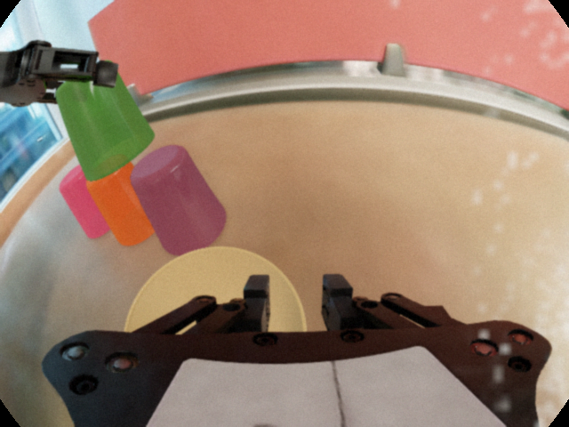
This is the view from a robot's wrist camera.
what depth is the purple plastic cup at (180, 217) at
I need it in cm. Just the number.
18.5

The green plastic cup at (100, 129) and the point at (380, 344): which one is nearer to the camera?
point at (380, 344)

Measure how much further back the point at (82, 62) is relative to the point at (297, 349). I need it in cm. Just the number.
5.7

